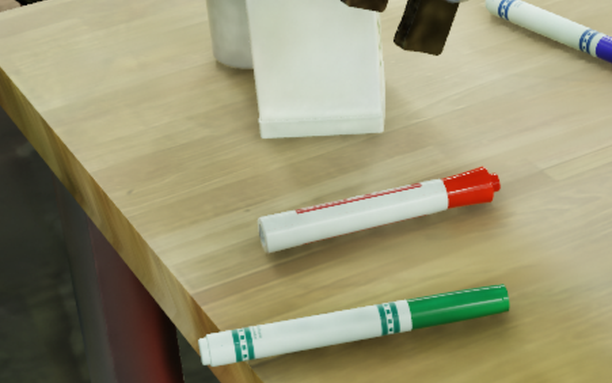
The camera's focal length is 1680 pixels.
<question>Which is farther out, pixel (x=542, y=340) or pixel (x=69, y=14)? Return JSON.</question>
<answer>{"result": "pixel (x=69, y=14)"}</answer>
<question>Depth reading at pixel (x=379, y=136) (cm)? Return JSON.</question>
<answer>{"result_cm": 89.9}</answer>
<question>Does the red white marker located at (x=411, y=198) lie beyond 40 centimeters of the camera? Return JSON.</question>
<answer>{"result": true}</answer>
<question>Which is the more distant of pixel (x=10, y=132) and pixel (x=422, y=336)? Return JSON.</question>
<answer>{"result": "pixel (x=10, y=132)"}</answer>
